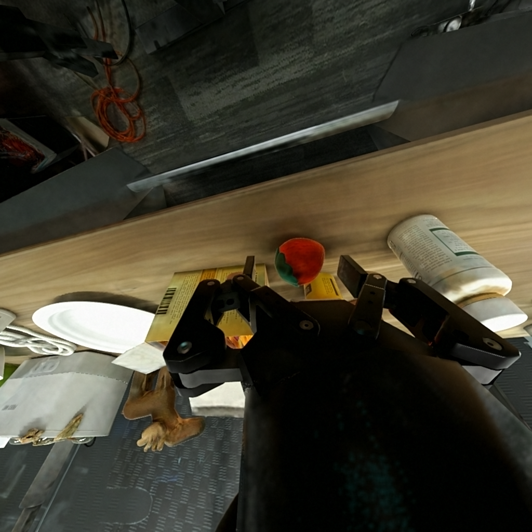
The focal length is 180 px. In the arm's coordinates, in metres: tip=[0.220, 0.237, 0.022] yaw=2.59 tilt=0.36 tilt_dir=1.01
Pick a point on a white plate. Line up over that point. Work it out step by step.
White plate: pixel (83, 321)
Spot straight below the gripper: (293, 249)
Error right in the picture ≈ -0.339 m
Error up in the picture ≈ -0.163 m
Picture right, in the arm's axes = (cos(yaw), sin(yaw)) = (cos(2.59), sin(2.59)) = (-0.852, 0.524)
Picture up, in the arm's axes = (-sin(yaw), cos(yaw)) = (-0.524, -0.852)
Move = error right × picture right + error up × picture up = -0.339 × (-0.852, 0.524) + (-0.163) × (-0.524, -0.852) = (0.374, -0.039) m
Target = tip + move = (0.220, 0.237) + (0.374, -0.039) = (0.594, 0.198) m
Distance to move = √(0.374² + (-0.039)²) = 0.376 m
Already lined up (within 0.02 m)? 0.376 ≥ 0.02, so no
